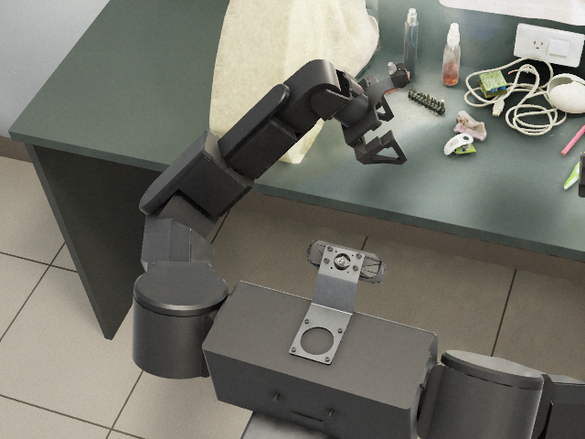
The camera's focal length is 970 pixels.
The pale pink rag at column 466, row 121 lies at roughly 1.8 m from the camera.
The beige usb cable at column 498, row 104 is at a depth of 1.8 m.
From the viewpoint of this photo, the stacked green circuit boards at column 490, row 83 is 1.8 m away.
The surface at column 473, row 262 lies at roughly 2.5 m from the camera.
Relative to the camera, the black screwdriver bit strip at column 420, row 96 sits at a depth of 1.8 m.
